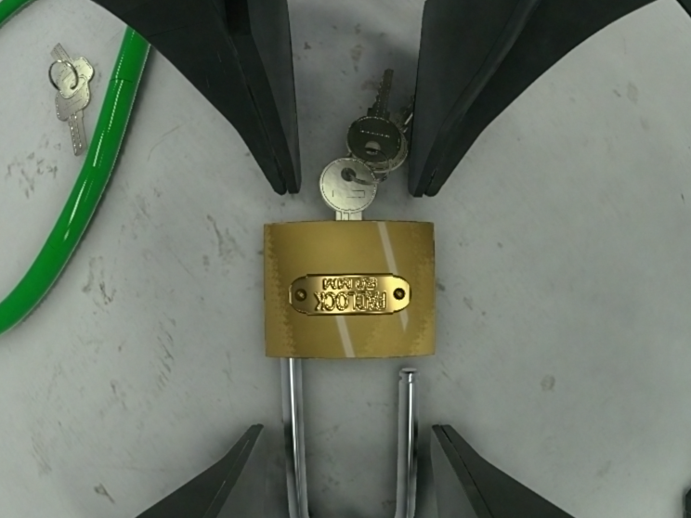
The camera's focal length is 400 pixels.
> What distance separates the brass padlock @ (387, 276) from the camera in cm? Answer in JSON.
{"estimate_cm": 12.8}
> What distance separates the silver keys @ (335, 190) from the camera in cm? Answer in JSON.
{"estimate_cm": 13.6}
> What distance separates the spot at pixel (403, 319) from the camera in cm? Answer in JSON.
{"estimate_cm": 12.8}
